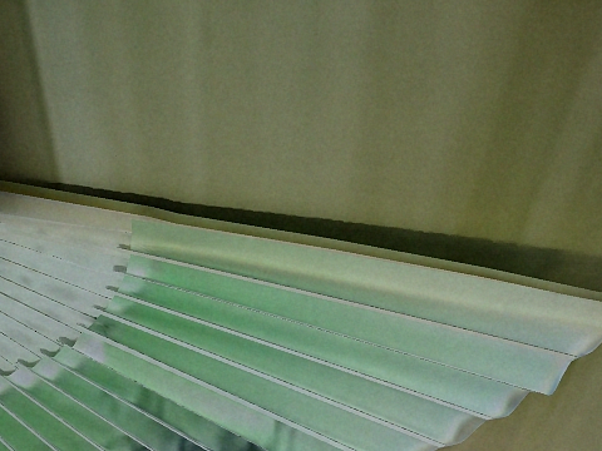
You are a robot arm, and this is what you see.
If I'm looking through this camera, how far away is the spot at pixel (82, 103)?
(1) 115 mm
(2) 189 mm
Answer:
2
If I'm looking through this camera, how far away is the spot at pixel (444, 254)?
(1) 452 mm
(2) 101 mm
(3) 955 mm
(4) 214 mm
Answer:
4
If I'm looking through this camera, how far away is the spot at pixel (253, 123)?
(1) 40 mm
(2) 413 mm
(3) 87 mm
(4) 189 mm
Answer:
4
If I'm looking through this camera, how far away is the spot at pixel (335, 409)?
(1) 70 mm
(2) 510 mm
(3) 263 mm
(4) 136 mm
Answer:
3
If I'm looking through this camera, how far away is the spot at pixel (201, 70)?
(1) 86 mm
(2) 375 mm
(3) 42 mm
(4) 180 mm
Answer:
4
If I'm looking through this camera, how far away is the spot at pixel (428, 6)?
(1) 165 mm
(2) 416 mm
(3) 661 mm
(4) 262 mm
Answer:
1
